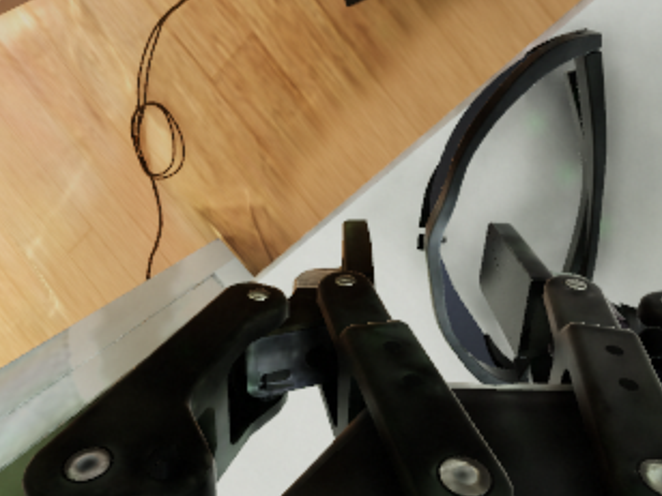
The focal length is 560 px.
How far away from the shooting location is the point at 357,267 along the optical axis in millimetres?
133

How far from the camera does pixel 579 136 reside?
0.19 m

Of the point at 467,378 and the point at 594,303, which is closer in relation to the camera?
the point at 594,303

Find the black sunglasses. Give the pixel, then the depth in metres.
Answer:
(450,312), 0.232 metres

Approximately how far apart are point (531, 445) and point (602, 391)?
1.3 cm

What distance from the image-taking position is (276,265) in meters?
0.28

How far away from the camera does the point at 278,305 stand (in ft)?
0.37

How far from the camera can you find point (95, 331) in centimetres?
94.3

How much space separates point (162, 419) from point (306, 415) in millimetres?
238

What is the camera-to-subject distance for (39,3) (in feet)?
3.96

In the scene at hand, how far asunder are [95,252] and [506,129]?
1.39 metres

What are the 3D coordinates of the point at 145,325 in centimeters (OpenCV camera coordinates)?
(-33.3, 13.6, 102.4)

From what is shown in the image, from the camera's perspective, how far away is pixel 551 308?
0.12 metres

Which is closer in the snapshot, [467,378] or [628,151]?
[628,151]

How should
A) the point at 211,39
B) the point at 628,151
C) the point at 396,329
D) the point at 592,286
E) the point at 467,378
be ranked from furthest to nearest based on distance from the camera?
the point at 211,39, the point at 467,378, the point at 628,151, the point at 592,286, the point at 396,329

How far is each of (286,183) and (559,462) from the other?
105.1cm

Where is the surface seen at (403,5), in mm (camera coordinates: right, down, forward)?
(117, -395, 891)

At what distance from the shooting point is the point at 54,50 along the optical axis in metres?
1.24
